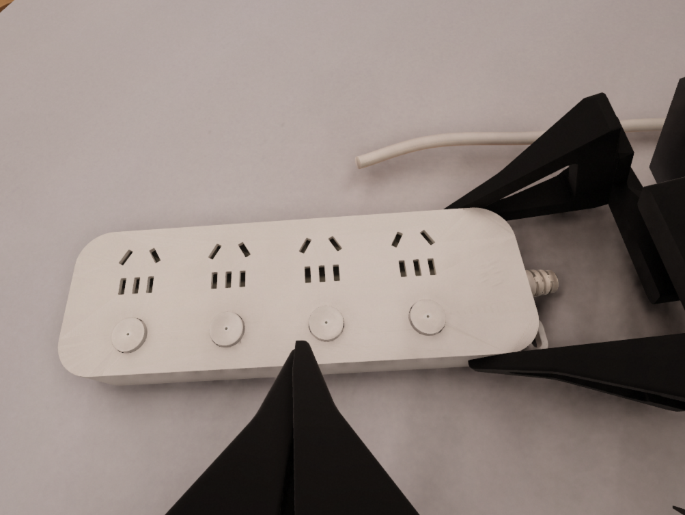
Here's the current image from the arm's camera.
Tell me the distance from the camera to the white power strip seen at (210, 325).
(A) 172 millimetres (B) 87 millimetres
(A) 172 millimetres
Can you measure the surface at (10, 145) to the white power strip seen at (210, 325)?
(A) 406 millimetres (B) 204 millimetres (C) 811 millimetres
(B) 204 millimetres
Who's closer to the camera, the surface at (76, 79) or the surface at (567, 452)?
(A) the surface at (567, 452) (B) the surface at (76, 79)
(A) the surface at (567, 452)
Can you measure the surface at (57, 76) to the surface at (76, 79)?
(A) 15 millimetres (B) 44 millimetres (C) 26 millimetres
(A) 15 millimetres
How far does the surface at (644, 52) lie from the point of view of this shot?
(A) 445 millimetres (B) 280 millimetres
(B) 280 millimetres
Checking: how far is the surface at (57, 76) from my camera right now?
(A) 270 millimetres (B) 607 millimetres (C) 909 millimetres (D) 405 millimetres
(A) 270 millimetres
